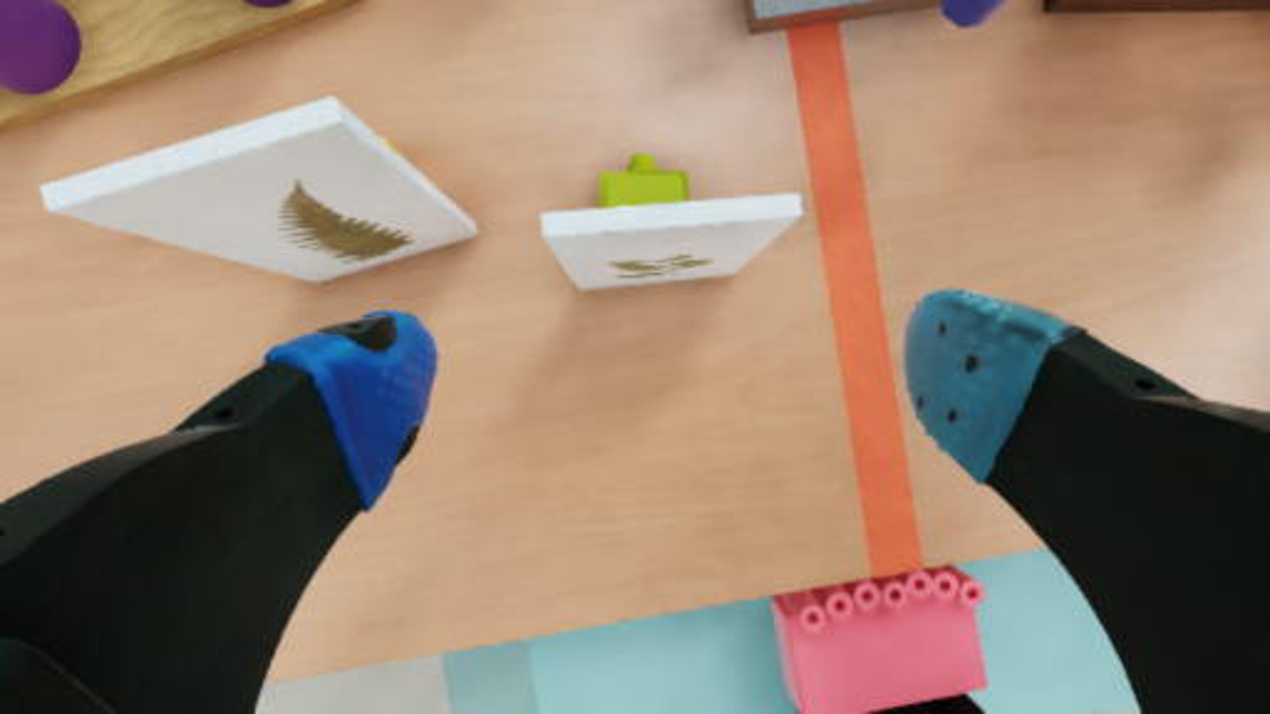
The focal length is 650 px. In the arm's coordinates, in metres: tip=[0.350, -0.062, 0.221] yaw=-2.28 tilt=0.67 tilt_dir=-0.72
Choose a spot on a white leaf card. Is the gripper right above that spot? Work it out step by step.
White leaf card: at (643, 209)
Spot straight below the gripper: (643, 339)
Error right in the picture ≈ -0.003 m
Error up in the picture ≈ 0.026 m
Picture right, in the arm's axes = (cos(yaw), sin(yaw)) = (cos(-2.28), sin(-2.28)) = (-0.651, -0.759)
Picture up, in the arm's axes = (-sin(yaw), cos(yaw)) = (0.759, -0.651)
Move = error right · picture right + error up · picture up = -0.003 · (-0.651, -0.759) + 0.026 · (0.759, -0.651) = (0.022, -0.015) m
New position = tip + move = (0.350, -0.062) + (0.022, -0.015) = (0.372, -0.077) m
Distance to move = √(0.022² + (-0.015)²) = 0.027 m
Lined up (within 0.02 m)? 0.027 ≥ 0.02, so no
